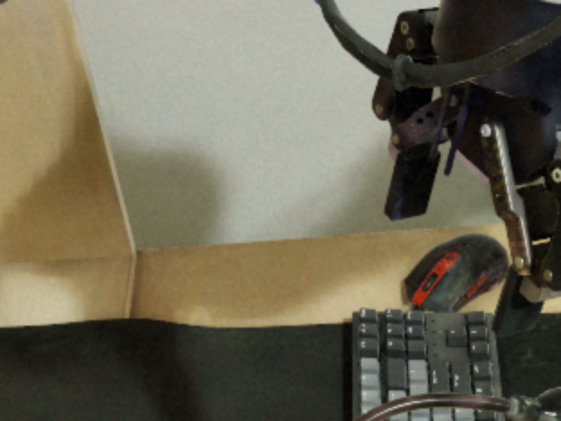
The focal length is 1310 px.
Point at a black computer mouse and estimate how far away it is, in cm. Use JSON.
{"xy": [482, 263], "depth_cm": 127.1}
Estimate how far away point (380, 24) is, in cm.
158.1
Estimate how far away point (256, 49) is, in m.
1.611
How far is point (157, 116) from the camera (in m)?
1.687
